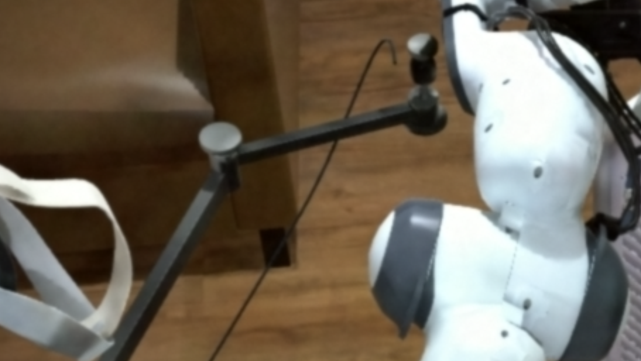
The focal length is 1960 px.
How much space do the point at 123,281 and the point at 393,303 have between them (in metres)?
0.251

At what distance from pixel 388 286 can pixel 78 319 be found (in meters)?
0.304

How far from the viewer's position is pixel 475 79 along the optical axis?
169.8cm

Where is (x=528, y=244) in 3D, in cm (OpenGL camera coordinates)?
(16.9, -5.2, -158.4)

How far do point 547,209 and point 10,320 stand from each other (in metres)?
0.437

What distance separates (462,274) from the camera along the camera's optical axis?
1569 mm

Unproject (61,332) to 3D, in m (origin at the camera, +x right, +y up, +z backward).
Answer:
(-0.206, -0.121, -1.564)

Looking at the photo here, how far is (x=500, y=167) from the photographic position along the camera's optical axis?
5.181 feet

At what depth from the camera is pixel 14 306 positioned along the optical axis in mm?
1521

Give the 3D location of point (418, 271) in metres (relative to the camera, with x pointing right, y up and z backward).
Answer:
(0.079, -0.073, -1.569)

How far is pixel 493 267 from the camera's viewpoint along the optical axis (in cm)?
157.2

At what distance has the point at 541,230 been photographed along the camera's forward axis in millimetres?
1592

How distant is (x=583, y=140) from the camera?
1593 mm

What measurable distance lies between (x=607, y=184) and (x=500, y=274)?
2.308 ft

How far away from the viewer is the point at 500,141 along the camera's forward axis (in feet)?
5.198

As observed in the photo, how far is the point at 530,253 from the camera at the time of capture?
1580 millimetres

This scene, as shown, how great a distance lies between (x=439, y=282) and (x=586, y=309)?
4.77 inches
